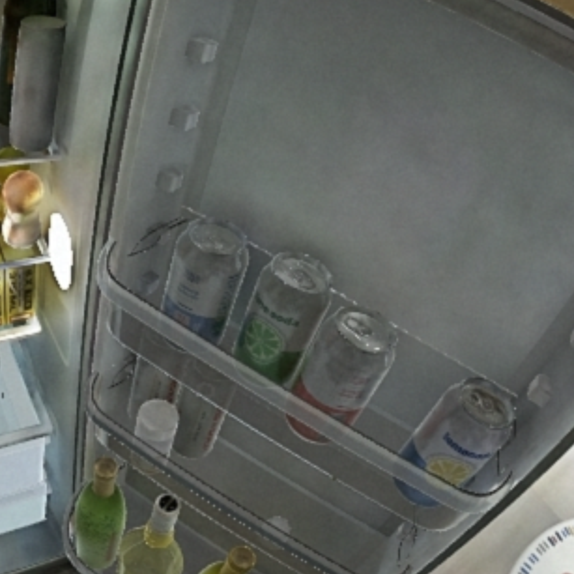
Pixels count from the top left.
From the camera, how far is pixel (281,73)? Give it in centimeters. About 44.9 cm.
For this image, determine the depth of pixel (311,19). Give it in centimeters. It's roughly 41.6 cm from the lens.
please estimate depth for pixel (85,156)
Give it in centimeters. It's 61.3 cm away.
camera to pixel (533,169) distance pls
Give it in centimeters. Somewhere near 39.8 cm.
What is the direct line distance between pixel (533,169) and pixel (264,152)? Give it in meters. My estimate is 0.228 m.
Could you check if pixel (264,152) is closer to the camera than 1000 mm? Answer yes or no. yes
